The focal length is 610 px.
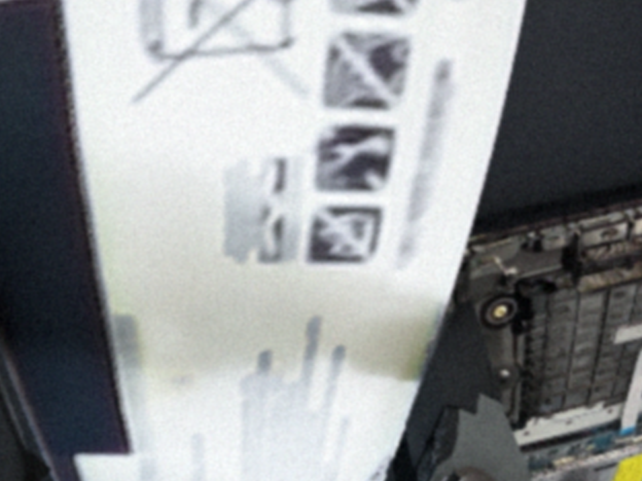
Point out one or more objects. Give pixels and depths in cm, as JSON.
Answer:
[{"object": "white laptop battery", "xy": [301, 103], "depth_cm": 9.3}]

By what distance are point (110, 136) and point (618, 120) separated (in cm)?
14.3

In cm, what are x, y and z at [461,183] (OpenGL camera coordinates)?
(2.5, 1.0, -10.6)

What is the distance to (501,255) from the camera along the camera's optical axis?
18.1 cm

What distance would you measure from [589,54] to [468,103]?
8.1 centimetres

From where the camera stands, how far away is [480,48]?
0.091 m

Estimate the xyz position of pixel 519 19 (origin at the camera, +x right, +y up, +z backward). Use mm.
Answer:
(31, 34, -89)

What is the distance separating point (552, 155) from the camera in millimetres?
172

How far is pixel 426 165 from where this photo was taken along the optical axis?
103 millimetres

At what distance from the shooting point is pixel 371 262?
0.374 feet

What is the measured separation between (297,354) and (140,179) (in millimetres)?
51

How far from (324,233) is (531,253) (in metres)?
0.097

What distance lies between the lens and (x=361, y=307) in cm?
12.1

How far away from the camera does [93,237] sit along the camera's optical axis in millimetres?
103

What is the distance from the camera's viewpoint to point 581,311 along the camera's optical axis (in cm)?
20.0
